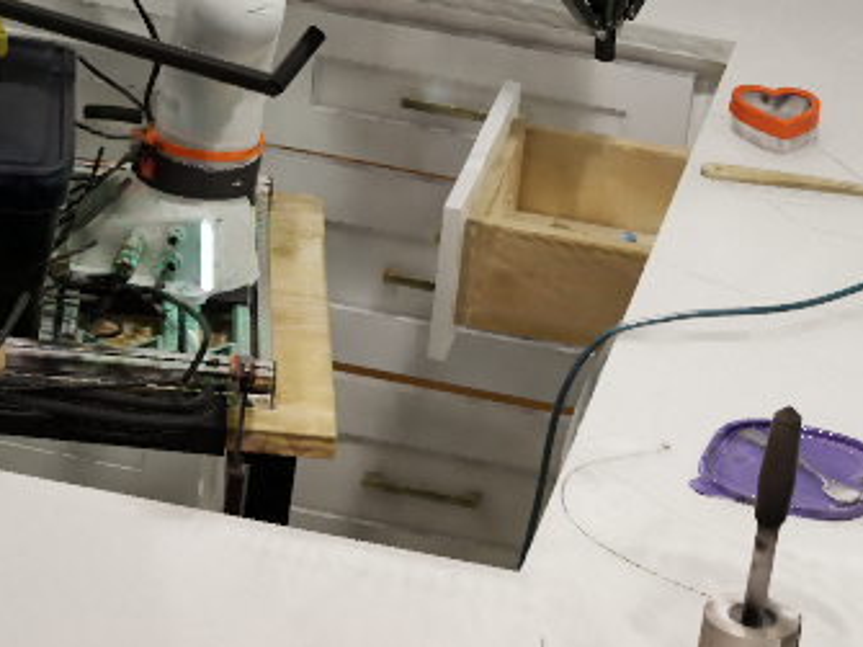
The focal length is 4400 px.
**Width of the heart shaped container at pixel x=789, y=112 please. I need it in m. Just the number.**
0.09

